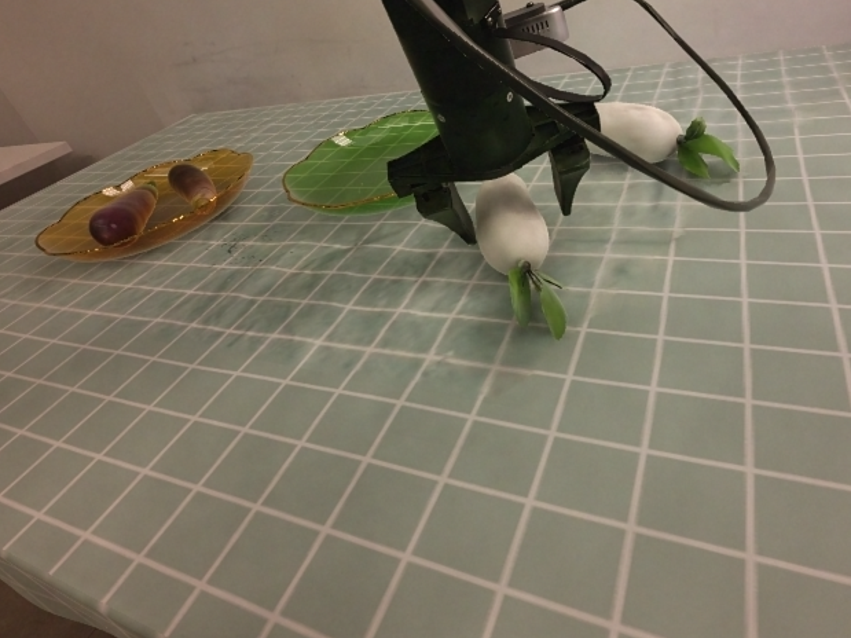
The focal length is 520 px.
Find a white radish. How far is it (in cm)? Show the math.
Pixel: (630, 125)
Edges: (660, 160), (672, 116)
Size in the image = √((672 - 660)² + (160 - 116)²) = 46 px
Actual size ≈ 4.1 cm
Depth = focal length × actual size / size in the image = 520 × 4.1 / 46 = 46.3 cm
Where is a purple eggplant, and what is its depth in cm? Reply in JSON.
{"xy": [102, 222], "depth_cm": 56.3}
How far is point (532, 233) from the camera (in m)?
0.370
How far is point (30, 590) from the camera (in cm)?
33.8
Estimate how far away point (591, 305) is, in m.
0.357
